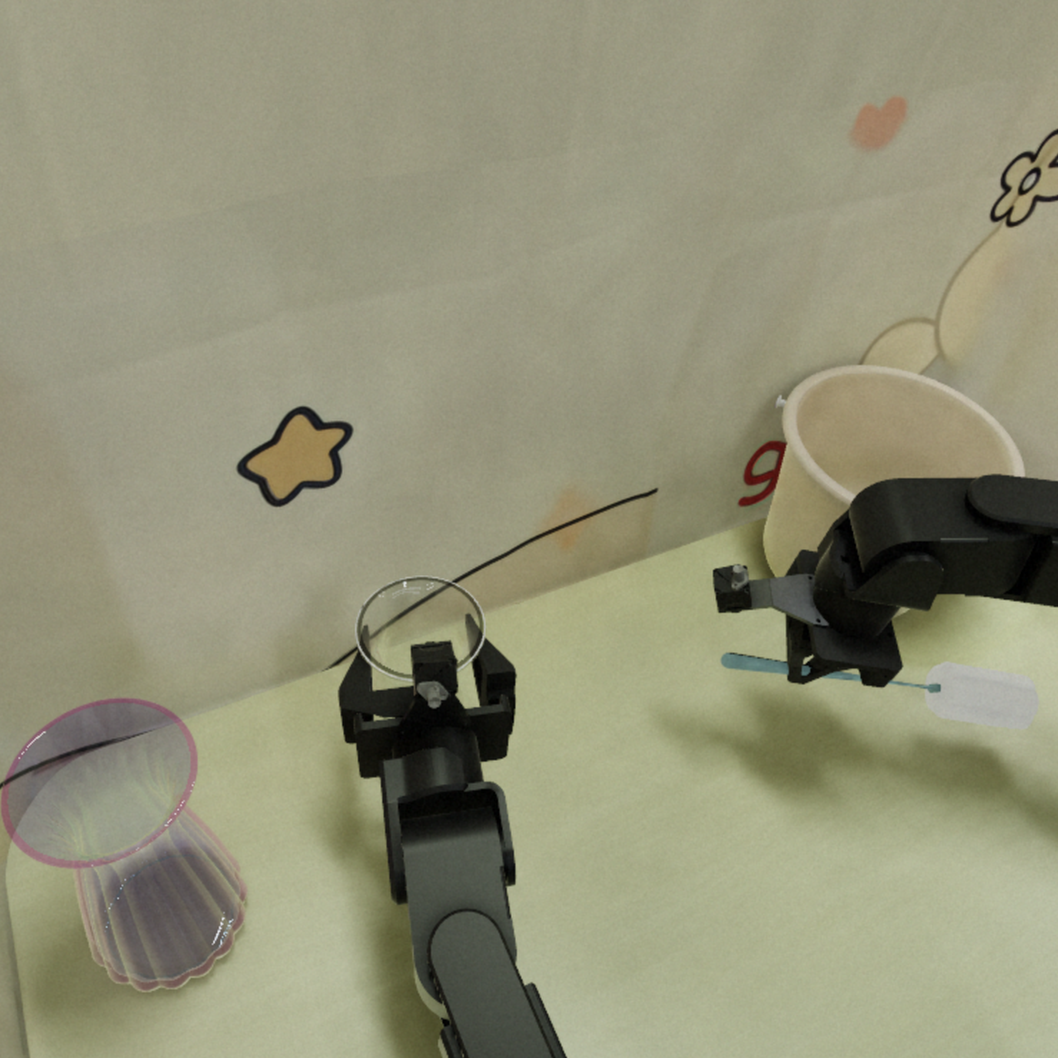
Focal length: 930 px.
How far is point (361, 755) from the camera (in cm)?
61.6
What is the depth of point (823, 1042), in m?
0.666
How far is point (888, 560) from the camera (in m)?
0.612
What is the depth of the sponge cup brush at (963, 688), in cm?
74.4
